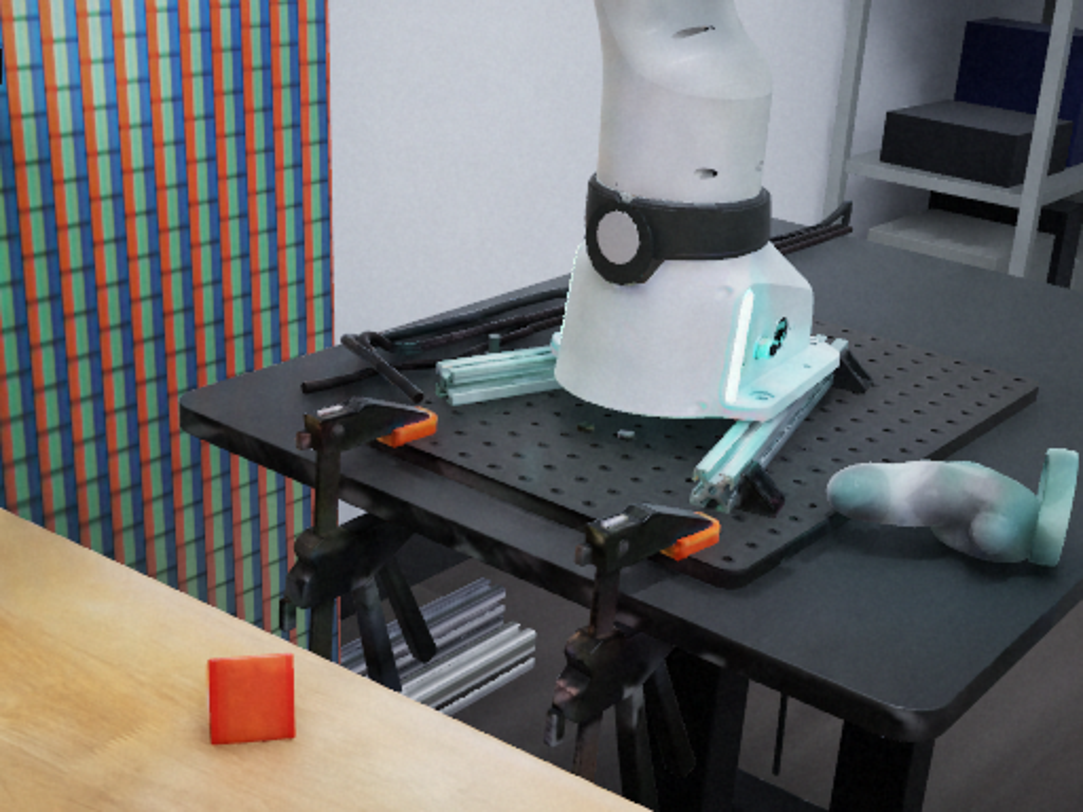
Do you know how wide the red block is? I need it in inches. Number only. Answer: 1.5
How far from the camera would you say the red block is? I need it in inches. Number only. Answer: 27.4
